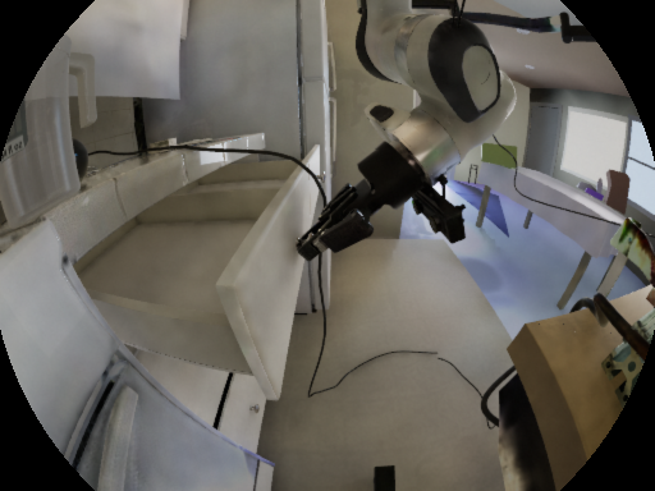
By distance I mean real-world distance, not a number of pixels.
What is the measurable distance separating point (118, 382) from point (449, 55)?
1.342ft

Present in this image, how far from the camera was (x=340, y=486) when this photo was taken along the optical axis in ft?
1.57

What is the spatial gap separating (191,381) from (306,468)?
23.28 inches

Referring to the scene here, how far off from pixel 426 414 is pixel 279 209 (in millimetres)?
971

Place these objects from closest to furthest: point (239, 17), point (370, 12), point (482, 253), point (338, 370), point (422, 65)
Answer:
point (422, 65), point (370, 12), point (239, 17), point (338, 370), point (482, 253)

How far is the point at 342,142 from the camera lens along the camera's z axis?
158.7 cm

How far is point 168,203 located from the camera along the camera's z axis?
1.550ft

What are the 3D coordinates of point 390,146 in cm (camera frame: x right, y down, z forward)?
(6.9, -10.9, 23.3)

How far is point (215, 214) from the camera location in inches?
19.17

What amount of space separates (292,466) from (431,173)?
93.9 cm

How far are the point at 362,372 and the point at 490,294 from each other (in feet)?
3.45

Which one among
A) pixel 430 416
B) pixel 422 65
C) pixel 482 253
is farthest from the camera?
pixel 482 253

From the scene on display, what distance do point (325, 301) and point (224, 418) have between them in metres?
0.78

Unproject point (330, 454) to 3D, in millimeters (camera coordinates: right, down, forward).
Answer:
(11, 745, 593)

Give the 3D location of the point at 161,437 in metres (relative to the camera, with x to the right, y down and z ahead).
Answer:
(-0.193, 0.225, 0.154)

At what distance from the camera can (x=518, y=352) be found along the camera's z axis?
103 mm

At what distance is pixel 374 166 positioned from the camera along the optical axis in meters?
0.24

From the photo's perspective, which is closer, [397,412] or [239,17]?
[239,17]

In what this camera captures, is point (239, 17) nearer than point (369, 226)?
No

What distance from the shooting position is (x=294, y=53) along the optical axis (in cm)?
59.8

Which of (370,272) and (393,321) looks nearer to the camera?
(393,321)

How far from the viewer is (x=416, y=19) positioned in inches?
5.18

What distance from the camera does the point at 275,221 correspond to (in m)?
0.20
